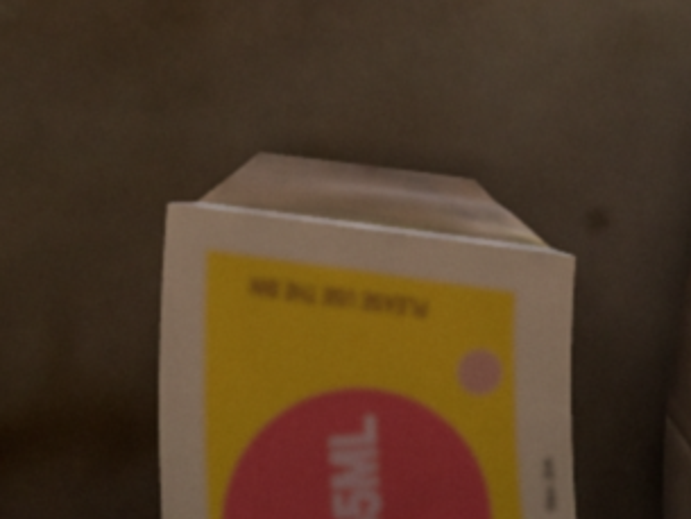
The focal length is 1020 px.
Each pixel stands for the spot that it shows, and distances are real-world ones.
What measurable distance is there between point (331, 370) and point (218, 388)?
1.6 centimetres

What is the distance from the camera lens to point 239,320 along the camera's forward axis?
5.58 inches

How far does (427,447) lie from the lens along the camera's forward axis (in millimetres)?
142

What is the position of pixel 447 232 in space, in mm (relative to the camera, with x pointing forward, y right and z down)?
(163, 17, -4)

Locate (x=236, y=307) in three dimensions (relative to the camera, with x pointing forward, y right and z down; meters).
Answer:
(0.142, -0.015, 0.006)

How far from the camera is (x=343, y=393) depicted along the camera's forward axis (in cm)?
14.2

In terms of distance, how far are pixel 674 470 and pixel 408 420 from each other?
139mm

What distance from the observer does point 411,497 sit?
0.467 feet

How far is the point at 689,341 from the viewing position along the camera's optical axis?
251 millimetres

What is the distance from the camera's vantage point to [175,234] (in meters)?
0.141

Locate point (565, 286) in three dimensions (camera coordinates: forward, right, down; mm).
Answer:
(139, 30, 4)

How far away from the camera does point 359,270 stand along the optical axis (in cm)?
14.0

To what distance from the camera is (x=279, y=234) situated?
0.141 meters

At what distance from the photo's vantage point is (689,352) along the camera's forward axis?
25.0cm
